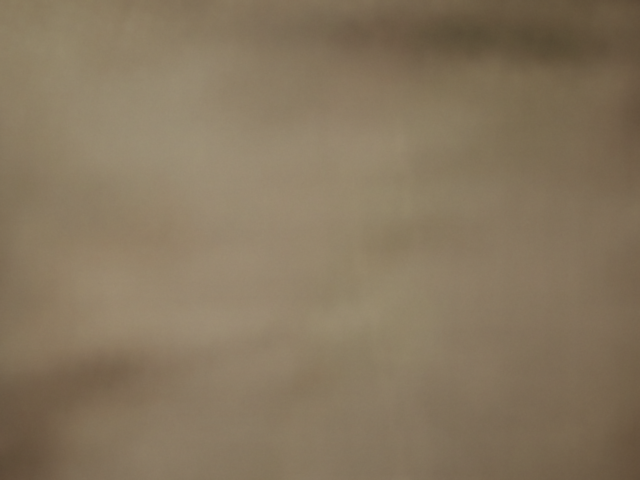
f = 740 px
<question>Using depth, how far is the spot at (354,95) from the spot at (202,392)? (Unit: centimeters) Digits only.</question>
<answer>3.0</answer>
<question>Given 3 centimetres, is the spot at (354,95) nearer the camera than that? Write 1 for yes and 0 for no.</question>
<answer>0</answer>
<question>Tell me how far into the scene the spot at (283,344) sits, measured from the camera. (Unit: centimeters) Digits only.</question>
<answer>6.7</answer>
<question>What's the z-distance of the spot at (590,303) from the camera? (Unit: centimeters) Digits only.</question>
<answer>6.5</answer>
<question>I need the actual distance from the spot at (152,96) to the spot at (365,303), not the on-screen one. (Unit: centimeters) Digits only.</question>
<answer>2.6</answer>
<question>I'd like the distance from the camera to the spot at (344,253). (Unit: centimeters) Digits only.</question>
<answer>6.5</answer>
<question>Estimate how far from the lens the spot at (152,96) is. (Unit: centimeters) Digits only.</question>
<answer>6.4</answer>
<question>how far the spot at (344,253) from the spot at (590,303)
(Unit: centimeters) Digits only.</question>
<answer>2.2</answer>
